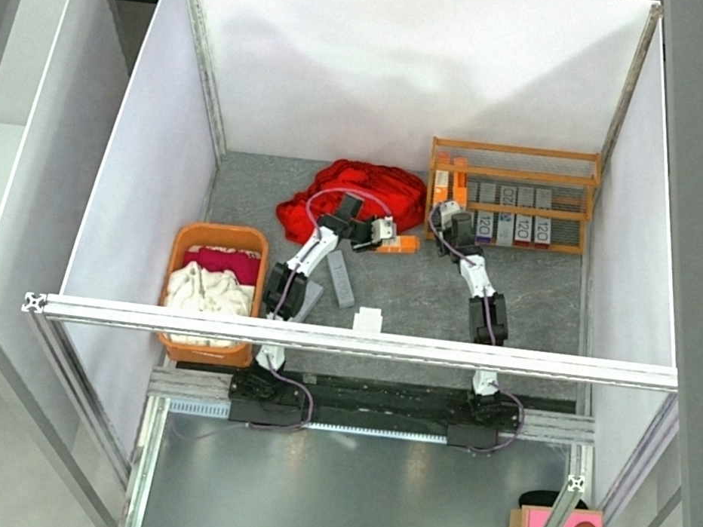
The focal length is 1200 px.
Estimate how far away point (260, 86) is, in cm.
345.0
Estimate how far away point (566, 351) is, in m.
3.490
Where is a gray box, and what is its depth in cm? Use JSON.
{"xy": [342, 280], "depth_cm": 350.8}
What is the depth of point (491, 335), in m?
3.029
